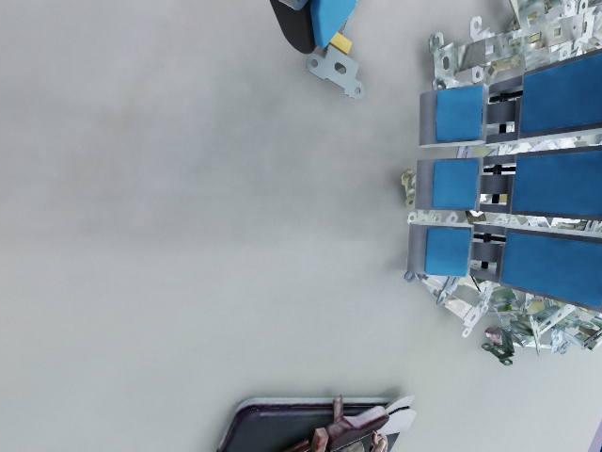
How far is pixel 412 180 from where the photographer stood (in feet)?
0.591

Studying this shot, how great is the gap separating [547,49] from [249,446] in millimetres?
324

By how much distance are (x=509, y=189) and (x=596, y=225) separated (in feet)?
0.641

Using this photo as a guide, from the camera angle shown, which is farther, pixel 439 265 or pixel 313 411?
pixel 313 411

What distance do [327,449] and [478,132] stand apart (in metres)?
0.232

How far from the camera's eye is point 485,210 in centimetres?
12.6

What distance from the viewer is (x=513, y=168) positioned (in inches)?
4.61

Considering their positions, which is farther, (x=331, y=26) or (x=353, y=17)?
(x=353, y=17)

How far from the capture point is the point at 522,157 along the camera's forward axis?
0.107 metres

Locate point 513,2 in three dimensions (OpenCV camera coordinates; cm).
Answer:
(13.6, -14.2, 16.6)

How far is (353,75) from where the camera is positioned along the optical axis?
136mm

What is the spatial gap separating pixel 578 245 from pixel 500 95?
7.1 centimetres

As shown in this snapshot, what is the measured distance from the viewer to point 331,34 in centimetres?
9.5

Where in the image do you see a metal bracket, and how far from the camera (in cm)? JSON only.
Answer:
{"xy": [470, 310], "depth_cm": 22.0}

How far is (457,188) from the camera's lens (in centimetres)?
12.2

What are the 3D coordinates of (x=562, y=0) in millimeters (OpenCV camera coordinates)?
(169, -144, 165)

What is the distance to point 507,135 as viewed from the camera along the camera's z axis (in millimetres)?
116

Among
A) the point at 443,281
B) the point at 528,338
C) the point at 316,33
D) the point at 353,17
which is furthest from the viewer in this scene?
the point at 528,338
